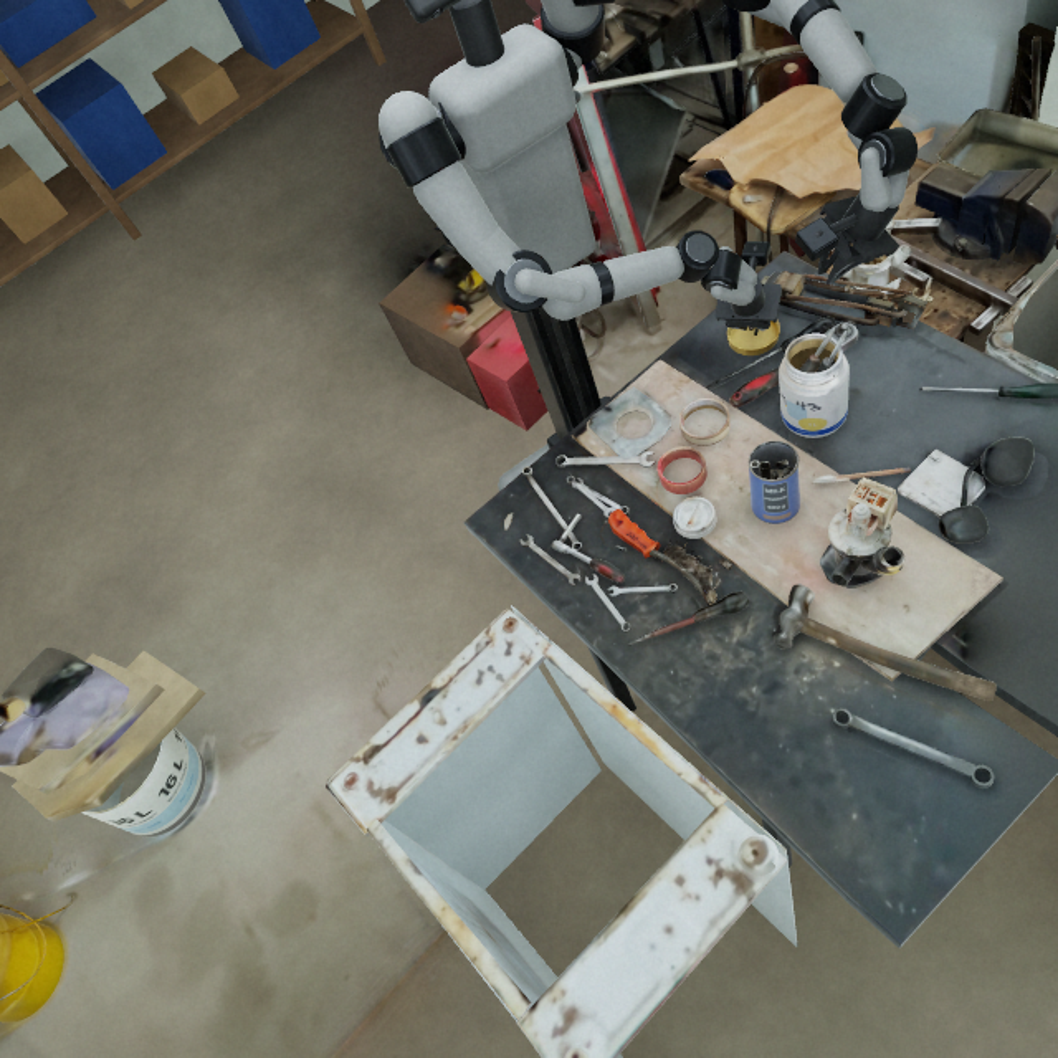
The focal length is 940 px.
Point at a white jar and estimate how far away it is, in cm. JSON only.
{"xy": [822, 400], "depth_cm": 143.8}
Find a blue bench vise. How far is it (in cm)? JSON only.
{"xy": [989, 205], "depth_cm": 163.3}
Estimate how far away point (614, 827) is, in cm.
207.5
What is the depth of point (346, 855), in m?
2.201
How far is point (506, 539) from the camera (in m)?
1.576
